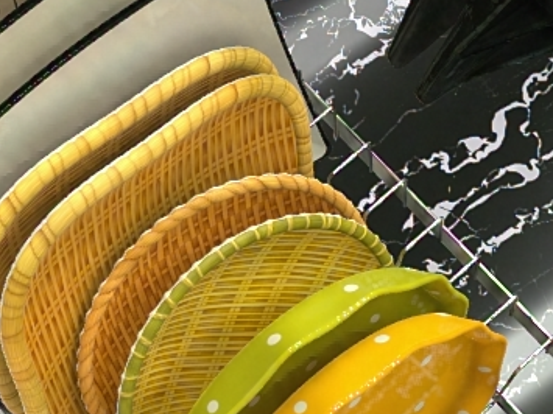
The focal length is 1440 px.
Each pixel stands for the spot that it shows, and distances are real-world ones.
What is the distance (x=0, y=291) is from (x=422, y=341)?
205 millimetres

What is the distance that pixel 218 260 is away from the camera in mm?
705

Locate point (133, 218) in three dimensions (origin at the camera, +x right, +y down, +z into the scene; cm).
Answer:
(-7.1, 0.6, 71.6)

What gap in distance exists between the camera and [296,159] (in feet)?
2.528

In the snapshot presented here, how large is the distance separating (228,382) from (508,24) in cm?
22.9

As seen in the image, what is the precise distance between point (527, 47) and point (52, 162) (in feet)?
0.827

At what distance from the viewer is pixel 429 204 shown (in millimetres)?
1185

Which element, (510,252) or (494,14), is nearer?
(494,14)

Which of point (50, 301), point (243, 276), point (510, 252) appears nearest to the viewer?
point (50, 301)

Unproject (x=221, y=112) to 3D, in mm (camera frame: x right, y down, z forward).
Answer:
(-27, -46, 703)

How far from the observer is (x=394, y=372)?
0.704 meters

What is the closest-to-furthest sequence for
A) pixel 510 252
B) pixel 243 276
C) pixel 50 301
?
pixel 50 301
pixel 243 276
pixel 510 252

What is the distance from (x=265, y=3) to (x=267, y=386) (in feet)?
0.619

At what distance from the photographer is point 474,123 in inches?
47.34

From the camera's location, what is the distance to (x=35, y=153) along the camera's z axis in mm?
698

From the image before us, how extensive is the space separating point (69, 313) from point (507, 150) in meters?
0.572

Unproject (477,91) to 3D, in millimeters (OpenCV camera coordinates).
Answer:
(169, -98, 1210)

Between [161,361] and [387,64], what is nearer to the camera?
[161,361]

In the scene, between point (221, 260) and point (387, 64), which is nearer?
point (221, 260)

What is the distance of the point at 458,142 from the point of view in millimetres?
1199

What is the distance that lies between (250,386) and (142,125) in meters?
0.143

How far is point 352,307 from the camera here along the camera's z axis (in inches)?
26.10

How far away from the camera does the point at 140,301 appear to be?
74.1 centimetres
